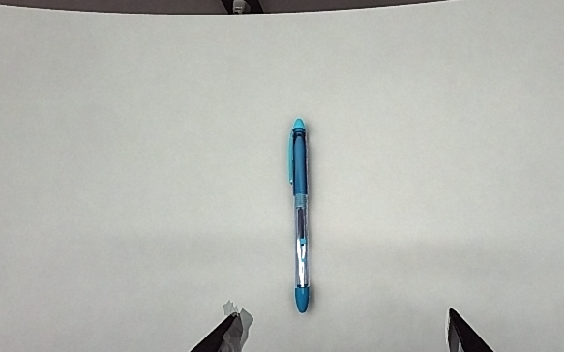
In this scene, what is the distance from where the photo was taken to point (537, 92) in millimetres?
217

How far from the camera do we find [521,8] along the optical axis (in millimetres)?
243

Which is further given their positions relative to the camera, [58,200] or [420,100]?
[58,200]

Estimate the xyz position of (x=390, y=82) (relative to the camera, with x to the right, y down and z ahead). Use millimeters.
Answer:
(100, -83, 261)

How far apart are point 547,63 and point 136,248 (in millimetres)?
380

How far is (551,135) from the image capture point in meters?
0.204

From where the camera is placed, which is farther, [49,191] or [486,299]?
[49,191]

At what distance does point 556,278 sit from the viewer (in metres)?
0.176

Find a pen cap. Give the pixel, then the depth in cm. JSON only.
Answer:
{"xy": [298, 181], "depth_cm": 24.6}

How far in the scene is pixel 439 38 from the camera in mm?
259

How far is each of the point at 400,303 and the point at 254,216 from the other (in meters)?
0.133

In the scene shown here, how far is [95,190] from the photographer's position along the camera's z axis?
12.29 inches

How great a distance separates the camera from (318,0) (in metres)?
0.705

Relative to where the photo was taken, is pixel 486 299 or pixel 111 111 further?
pixel 111 111

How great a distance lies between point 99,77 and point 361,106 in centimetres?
24.5

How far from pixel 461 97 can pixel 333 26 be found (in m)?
0.138

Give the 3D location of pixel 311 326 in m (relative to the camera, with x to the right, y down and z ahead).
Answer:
(0.026, 0.111, 0.224)

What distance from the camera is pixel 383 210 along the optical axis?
231 millimetres
